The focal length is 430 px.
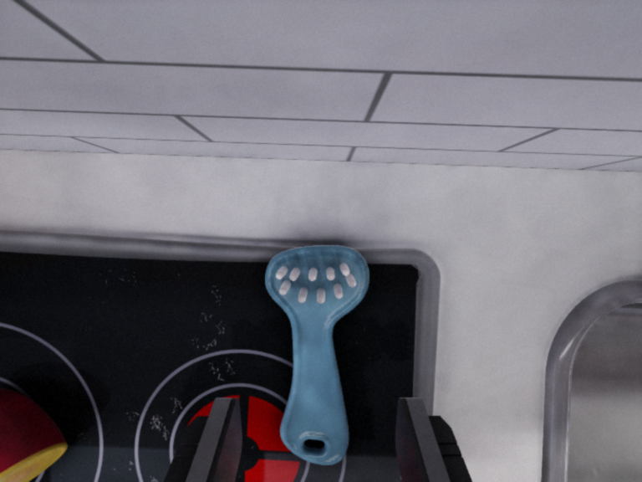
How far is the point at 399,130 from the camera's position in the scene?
12.1cm

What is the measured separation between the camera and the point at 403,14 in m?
0.054

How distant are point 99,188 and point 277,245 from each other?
81 millimetres

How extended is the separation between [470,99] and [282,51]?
0.143 feet

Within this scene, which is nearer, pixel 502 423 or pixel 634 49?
pixel 634 49

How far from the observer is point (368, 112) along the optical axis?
0.339ft

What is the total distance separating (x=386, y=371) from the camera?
187 mm

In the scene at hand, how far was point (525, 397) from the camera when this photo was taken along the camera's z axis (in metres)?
0.191

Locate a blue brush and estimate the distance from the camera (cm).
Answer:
(313, 286), 17.9 cm

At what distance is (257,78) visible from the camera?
0.081 m

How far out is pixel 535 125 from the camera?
0.110m

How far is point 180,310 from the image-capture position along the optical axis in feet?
0.610

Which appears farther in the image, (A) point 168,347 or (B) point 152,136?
(A) point 168,347

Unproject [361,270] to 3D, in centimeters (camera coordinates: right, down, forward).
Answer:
(1.7, 1.2, 17.8)

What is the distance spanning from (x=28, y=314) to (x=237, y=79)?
16.5 cm

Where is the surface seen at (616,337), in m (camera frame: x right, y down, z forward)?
(0.167, 0.055, 0.243)

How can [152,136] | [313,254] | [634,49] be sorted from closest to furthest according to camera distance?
[634,49] → [152,136] → [313,254]

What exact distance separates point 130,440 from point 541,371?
18.4 cm
